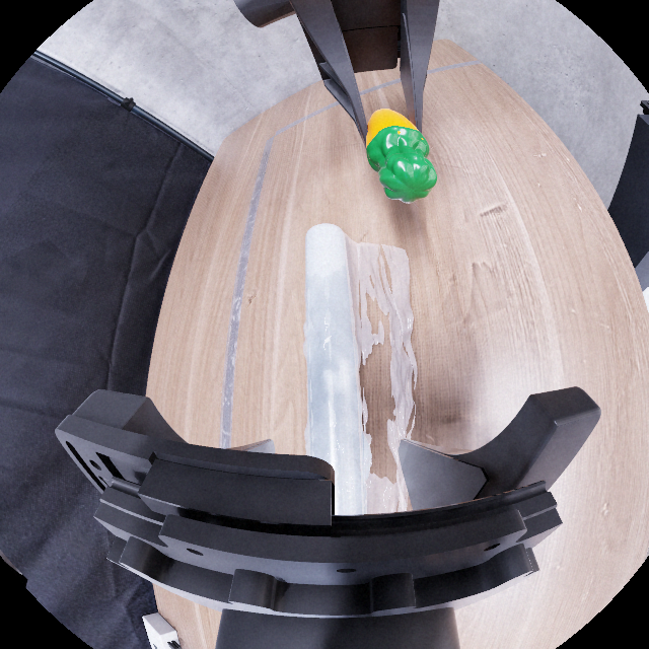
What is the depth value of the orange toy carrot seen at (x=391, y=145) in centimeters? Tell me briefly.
Estimated at 13.2cm.

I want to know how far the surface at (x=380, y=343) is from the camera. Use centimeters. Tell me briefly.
Its depth is about 24.6cm.

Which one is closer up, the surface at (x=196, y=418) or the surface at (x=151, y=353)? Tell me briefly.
The surface at (x=196, y=418), I think.

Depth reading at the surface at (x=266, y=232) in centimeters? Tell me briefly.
It's roughly 38.9cm from the lens.

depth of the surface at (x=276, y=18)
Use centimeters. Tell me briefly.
The surface at (x=276, y=18) sits about 12.9cm away.

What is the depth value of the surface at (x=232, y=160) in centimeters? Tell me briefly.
I'd estimate 57.9cm.

